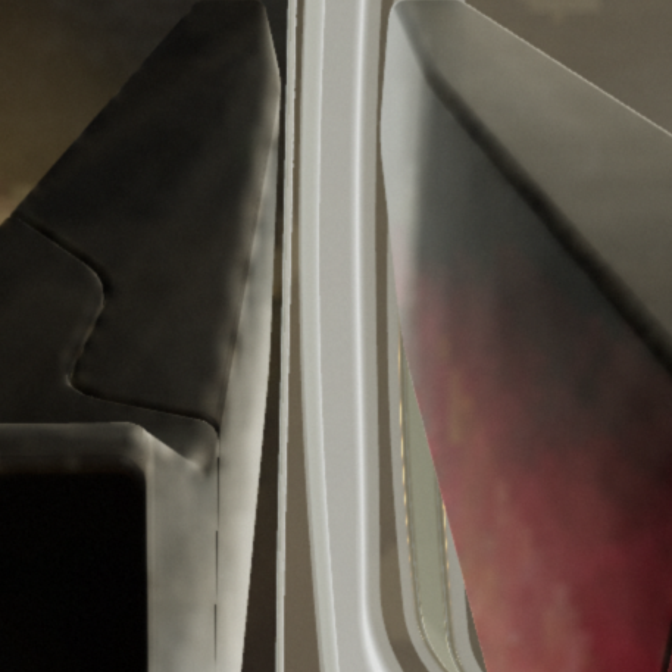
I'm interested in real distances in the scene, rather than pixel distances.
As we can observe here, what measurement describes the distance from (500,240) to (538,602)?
0.055 ft

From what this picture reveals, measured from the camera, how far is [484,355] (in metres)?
0.09

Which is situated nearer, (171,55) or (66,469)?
(66,469)

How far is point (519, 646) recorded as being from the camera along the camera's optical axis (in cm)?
9.0

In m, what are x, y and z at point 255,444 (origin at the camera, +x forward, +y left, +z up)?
(0.092, 0.004, -0.006)

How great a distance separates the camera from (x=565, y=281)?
0.08 meters

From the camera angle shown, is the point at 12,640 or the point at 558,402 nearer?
the point at 12,640

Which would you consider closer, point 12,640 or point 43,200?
point 12,640

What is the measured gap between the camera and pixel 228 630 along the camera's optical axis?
7.8 cm

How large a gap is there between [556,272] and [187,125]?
0.066 feet

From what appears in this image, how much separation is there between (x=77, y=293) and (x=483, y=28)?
0.04m

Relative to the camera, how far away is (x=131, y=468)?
0.123 ft

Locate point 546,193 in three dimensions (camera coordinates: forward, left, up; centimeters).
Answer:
(8.1, -0.9, 0.6)

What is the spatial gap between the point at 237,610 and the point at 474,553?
0.02 m

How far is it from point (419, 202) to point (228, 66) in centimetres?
1.3

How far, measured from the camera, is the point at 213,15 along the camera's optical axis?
0.337 feet

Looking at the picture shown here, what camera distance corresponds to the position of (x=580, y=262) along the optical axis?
76mm

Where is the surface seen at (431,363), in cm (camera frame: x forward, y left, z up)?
(10.0, -0.5, -0.2)

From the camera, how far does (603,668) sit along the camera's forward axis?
78 millimetres

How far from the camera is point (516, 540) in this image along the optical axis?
88 millimetres
